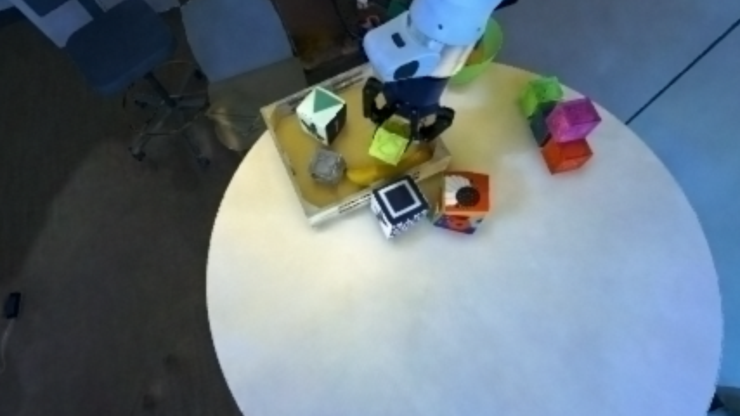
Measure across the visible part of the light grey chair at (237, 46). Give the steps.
Real size ≈ 40.2 cm
Edge pixels: (197, 61), (283, 31)
Size in pixels = √((283 - 197)² + (61 - 31)²) = 91 px
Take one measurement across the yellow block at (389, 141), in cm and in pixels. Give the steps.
Real size ≈ 7.4 cm
Edge pixels: (382, 159), (399, 119)
Size in pixels = √((399 - 382)² + (159 - 119)²) = 43 px
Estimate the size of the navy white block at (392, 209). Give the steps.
Real size ≈ 9.0 cm
Edge pixels: (376, 217), (422, 195)
Size in pixels = √((422 - 376)² + (217 - 195)²) = 51 px
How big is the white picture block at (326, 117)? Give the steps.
Real size ≈ 10.2 cm
Edge pixels: (301, 100), (342, 128)
Size in pixels = √((342 - 301)² + (128 - 100)²) = 50 px
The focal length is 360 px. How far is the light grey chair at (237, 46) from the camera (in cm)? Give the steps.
Depth = focal length × real size / size in pixels = 360 × 40.2 / 91 = 159.0 cm
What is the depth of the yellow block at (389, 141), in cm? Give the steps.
Depth = focal length × real size / size in pixels = 360 × 7.4 / 43 = 62.0 cm
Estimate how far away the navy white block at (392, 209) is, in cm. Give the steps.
Depth = focal length × real size / size in pixels = 360 × 9.0 / 51 = 63.5 cm
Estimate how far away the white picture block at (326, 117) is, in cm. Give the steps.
Depth = focal length × real size / size in pixels = 360 × 10.2 / 50 = 73.4 cm
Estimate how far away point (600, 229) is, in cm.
64.7
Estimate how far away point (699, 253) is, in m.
0.613
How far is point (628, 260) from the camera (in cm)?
62.3
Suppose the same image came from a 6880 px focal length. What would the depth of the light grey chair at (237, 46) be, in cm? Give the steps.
Depth = focal length × real size / size in pixels = 6880 × 40.2 / 91 = 3039.3 cm
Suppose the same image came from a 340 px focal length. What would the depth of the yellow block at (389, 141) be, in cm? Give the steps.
Depth = focal length × real size / size in pixels = 340 × 7.4 / 43 = 58.5 cm
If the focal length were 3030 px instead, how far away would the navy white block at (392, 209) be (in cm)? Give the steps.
Depth = focal length × real size / size in pixels = 3030 × 9.0 / 51 = 534.7 cm
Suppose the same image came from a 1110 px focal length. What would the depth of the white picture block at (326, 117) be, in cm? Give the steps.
Depth = focal length × real size / size in pixels = 1110 × 10.2 / 50 = 226.4 cm
